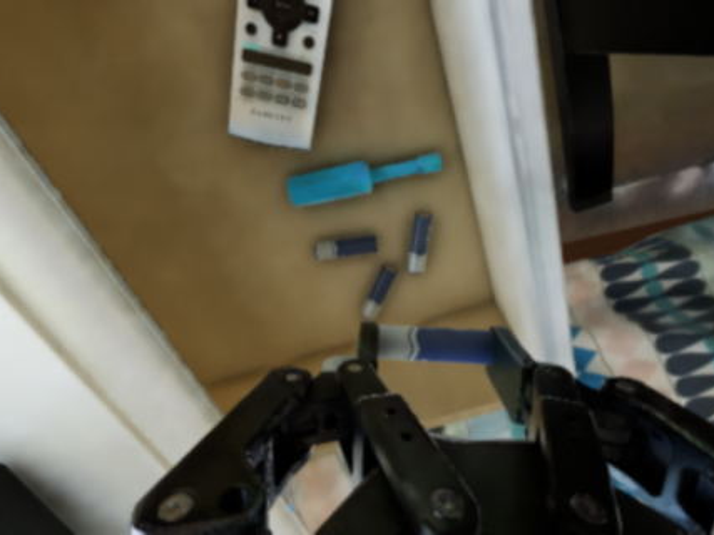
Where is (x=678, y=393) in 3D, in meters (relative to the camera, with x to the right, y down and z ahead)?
(0.277, 0.109, 0.335)

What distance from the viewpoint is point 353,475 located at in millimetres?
108

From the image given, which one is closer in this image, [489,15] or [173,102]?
[489,15]

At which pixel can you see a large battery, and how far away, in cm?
(450, 351), 16.0 cm

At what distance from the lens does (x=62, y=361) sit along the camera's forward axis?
154 mm

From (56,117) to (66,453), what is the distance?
0.218 meters

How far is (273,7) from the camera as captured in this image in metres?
0.223

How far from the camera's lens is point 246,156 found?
0.289 meters

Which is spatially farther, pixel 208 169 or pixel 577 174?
pixel 577 174

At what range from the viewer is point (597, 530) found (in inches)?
2.57

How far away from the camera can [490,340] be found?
6.30 inches

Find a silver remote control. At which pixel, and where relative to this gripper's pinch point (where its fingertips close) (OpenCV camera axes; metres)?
(280, 117), offset (-0.078, -0.123, 0.075)

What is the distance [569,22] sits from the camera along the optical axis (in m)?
0.549

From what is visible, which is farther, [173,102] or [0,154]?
[173,102]

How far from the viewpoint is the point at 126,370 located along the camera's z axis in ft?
0.533

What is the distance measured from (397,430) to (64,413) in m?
0.150

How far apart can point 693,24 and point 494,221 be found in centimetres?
30.1

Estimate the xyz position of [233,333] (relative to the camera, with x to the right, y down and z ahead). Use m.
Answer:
(-0.109, 0.059, 0.363)

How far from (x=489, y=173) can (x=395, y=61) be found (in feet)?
0.326
